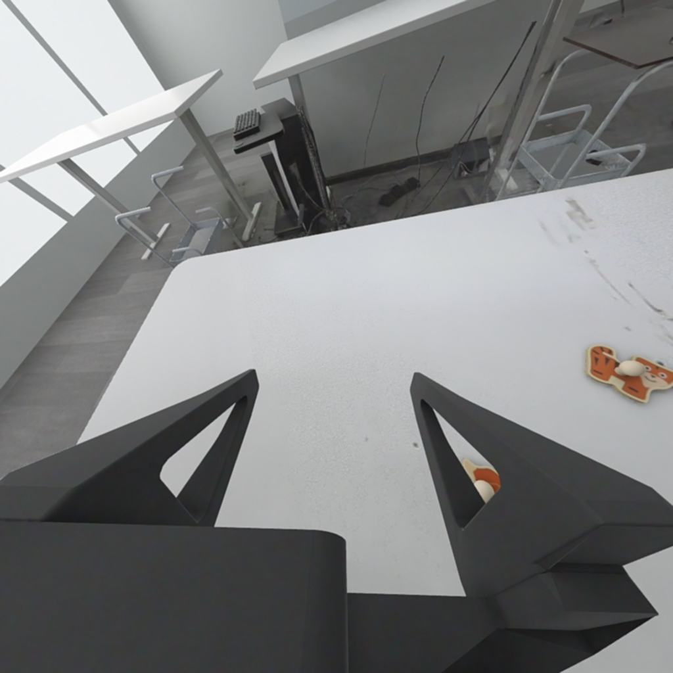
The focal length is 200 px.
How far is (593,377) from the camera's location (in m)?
0.171

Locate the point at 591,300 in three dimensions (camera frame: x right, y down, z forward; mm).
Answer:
(260, -37, 202)

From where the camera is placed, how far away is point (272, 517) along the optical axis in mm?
178

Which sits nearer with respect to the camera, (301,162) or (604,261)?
(604,261)

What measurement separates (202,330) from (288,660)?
1.145 feet

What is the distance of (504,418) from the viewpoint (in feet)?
0.210

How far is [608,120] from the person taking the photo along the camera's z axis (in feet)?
2.125

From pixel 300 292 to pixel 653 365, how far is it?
1.170ft

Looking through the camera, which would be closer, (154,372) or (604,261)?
(604,261)

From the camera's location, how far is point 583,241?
0.233m

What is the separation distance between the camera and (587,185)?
26.9cm

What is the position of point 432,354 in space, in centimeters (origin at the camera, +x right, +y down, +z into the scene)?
(10.3, 1.9, 21.2)

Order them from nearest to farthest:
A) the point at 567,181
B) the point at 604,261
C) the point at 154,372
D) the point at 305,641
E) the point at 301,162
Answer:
1. the point at 305,641
2. the point at 604,261
3. the point at 154,372
4. the point at 567,181
5. the point at 301,162

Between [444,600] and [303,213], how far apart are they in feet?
5.464

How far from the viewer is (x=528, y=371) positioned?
186mm

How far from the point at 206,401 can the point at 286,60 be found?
5.201 feet

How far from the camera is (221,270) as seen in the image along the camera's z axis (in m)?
0.365

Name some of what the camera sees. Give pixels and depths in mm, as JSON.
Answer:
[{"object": "keyboard", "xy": [245, 131], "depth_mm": 912}, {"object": "trolley", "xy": [546, 158], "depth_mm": 969}]
